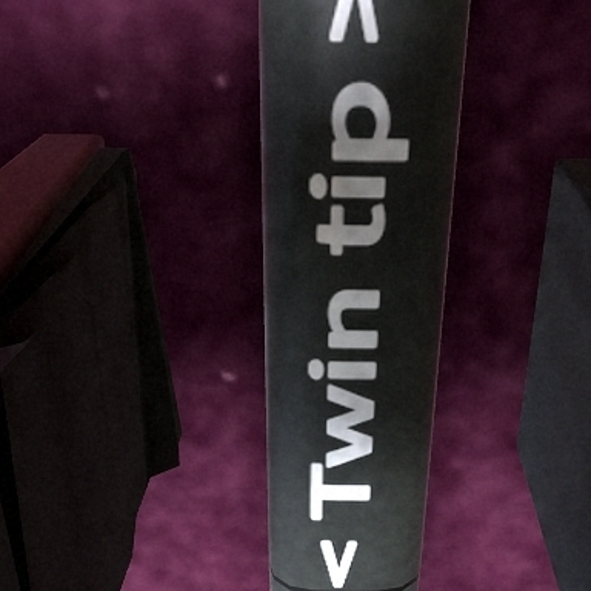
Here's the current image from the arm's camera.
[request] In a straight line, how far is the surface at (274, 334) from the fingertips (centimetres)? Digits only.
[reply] 1.0
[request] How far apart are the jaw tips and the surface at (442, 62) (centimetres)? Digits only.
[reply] 2.0
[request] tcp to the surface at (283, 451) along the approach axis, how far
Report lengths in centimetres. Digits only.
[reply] 0.5
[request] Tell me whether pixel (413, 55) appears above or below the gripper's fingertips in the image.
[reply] above
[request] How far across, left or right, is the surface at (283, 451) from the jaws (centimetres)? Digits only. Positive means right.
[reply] -0.5
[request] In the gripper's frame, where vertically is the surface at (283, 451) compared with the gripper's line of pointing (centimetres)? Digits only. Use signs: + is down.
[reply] 1.7
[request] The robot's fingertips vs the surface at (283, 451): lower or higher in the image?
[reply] higher
